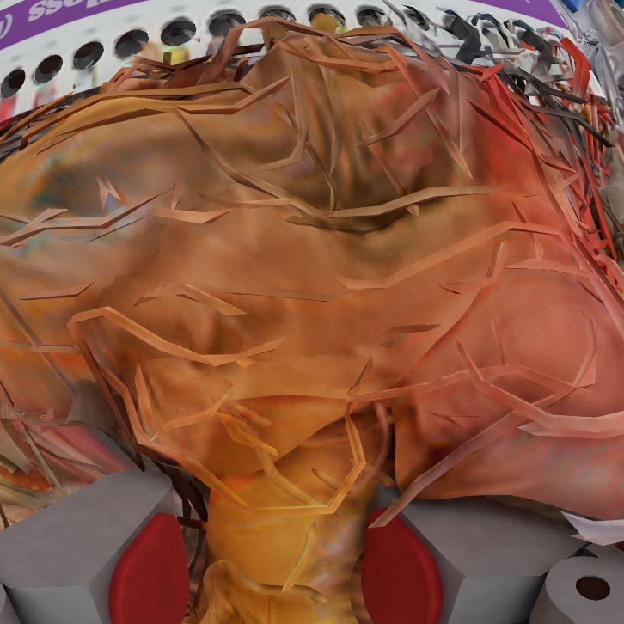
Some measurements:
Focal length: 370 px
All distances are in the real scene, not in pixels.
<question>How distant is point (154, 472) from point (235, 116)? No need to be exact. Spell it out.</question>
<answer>three inches</answer>
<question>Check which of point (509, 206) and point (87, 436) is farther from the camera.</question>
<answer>point (87, 436)</answer>
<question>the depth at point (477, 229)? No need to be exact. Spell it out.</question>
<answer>three inches</answer>
